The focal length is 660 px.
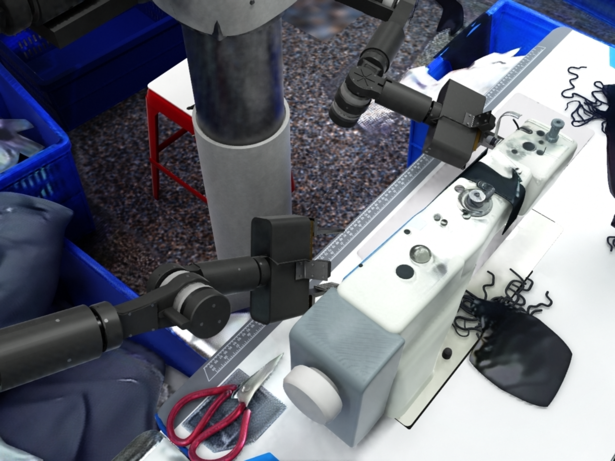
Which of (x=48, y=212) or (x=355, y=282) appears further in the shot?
(x=48, y=212)

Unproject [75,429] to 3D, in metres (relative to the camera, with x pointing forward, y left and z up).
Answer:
(1.403, 0.492, -0.421)

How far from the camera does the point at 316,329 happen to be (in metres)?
0.772

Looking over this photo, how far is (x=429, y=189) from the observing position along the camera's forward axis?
1.187 metres

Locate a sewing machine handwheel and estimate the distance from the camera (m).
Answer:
[311,403], 0.746 m

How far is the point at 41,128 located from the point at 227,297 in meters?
0.772

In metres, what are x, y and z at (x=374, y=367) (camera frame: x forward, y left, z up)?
(0.744, -0.075, -0.154)

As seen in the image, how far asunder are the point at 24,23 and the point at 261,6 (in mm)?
327

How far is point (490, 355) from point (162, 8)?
2.314 feet

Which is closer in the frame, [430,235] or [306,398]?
[306,398]

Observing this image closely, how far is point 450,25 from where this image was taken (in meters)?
2.696

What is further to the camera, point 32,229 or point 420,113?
point 32,229

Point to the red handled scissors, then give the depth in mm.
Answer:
(248, 386), 957 mm

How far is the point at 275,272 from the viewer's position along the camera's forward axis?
900 mm

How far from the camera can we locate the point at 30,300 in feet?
4.560

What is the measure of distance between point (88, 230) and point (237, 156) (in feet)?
3.489

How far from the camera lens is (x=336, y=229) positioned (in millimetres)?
987

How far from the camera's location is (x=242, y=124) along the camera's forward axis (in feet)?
3.699

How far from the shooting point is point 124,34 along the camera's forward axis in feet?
8.685
